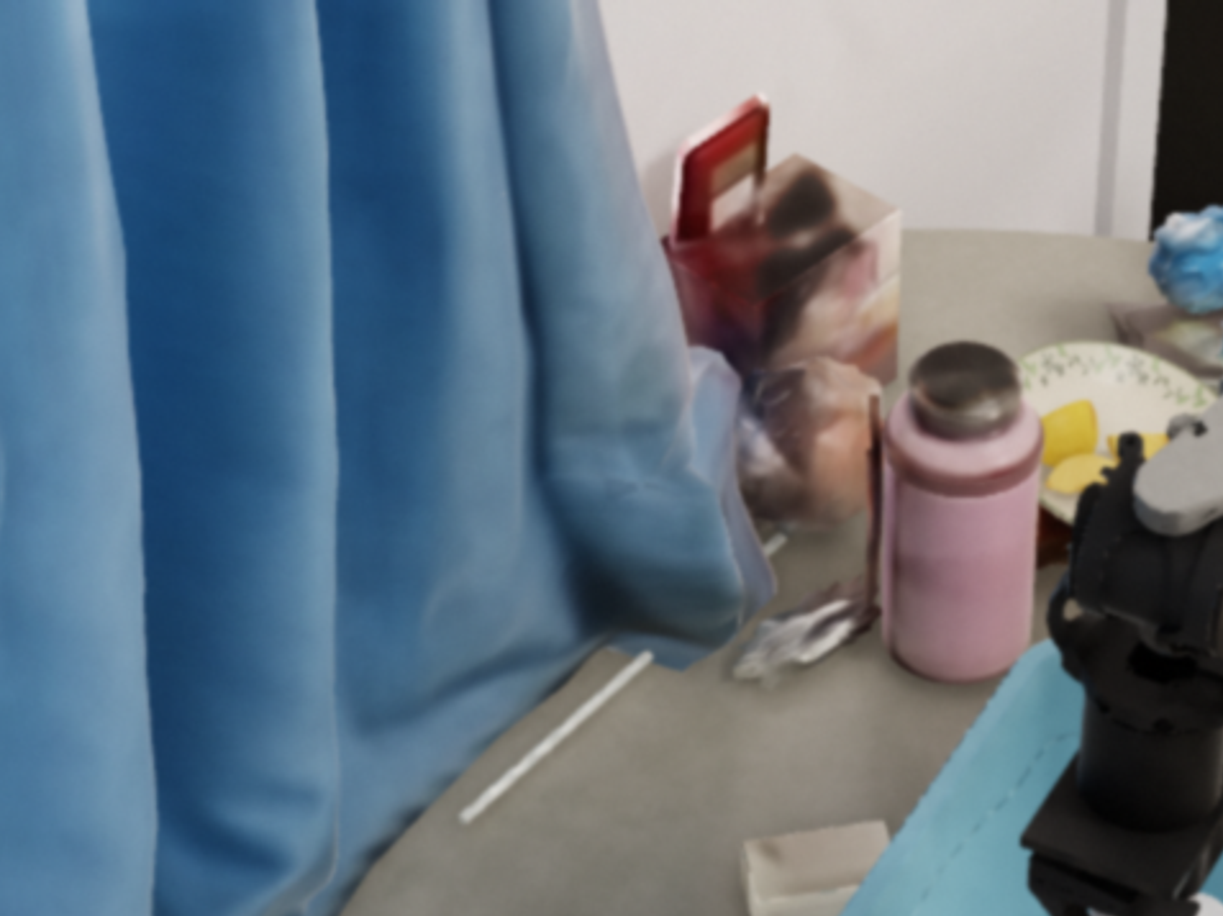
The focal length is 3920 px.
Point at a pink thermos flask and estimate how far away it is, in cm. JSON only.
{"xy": [949, 627], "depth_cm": 203.8}
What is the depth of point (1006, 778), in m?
1.839
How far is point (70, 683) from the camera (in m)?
1.615
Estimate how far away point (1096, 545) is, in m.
1.449
